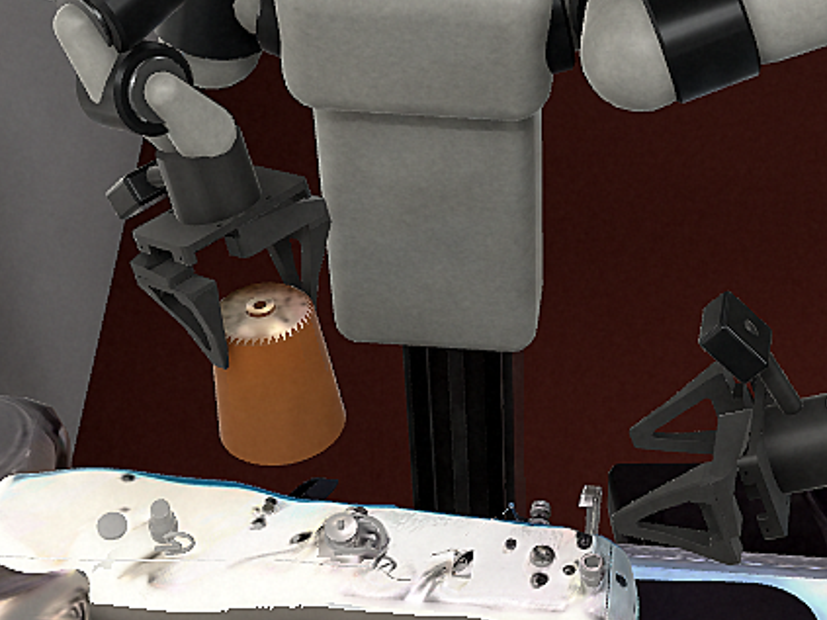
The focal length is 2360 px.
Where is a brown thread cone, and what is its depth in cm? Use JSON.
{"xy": [286, 390], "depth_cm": 154.8}
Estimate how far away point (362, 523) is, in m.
1.650
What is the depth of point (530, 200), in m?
1.840
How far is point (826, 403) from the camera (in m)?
1.450
